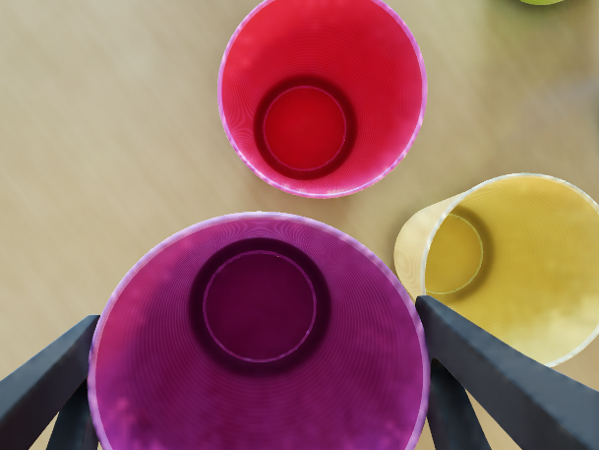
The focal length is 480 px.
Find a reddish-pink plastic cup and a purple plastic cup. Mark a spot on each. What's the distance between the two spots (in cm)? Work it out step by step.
Reddish-pink plastic cup: at (316, 66), depth ≈ 23.7 cm
Purple plastic cup: at (305, 367), depth ≈ 18.1 cm
Offset in the image plane ≈ 13.6 cm
Depth offset = 23.7 − 18.1 = 5.6 cm
Straight-line distance = √(offset in the image plane² + depth offset²) = √(13.6² + 5.6²) = 14.7 cm
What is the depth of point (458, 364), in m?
0.091
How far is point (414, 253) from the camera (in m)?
0.199
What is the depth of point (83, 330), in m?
0.103
